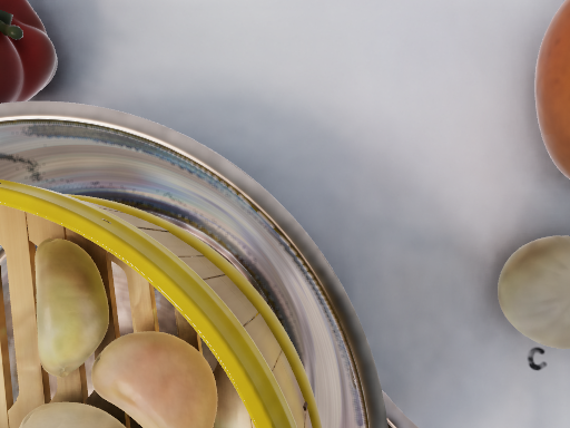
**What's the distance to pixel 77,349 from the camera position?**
0.145 metres, roughly.

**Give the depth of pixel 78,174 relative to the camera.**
It's roughly 0.231 metres from the lens.

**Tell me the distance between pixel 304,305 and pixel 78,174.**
About 0.133 metres.

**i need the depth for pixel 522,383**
Around 0.232 metres.

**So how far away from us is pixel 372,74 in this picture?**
0.240 metres.

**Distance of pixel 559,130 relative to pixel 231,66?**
roughly 0.163 metres

